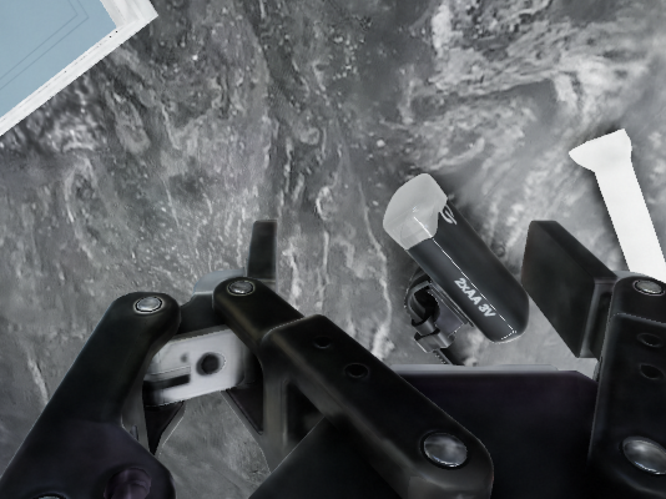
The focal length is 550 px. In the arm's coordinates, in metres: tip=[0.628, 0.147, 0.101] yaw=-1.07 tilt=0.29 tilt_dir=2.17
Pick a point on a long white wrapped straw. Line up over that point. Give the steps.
Long white wrapped straw: pixel (636, 223)
Where the gripper would land: (422, 144)
Offset right in the picture ≈ 0.092 m
Offset up in the picture ≈ -0.023 m
Picture right, in the arm's axes = (cos(yaw), sin(yaw)) = (cos(-1.07), sin(-1.07)) = (0.480, -0.877)
Picture up, in the arm's axes = (-sin(yaw), cos(yaw)) = (0.877, 0.480)
Move = offset right · picture right + offset up · picture up = 0.092 · (0.480, -0.877) + (-0.023) · (0.877, 0.480) = (0.024, -0.092) m
Goal = tip + move = (0.628, 0.147) + (0.024, -0.092) = (0.652, 0.055) m
Length of the move = √(0.024² + (-0.092)²) = 0.095 m
Already lined up (within 0.02 m)? 0.095 ≥ 0.02, so no
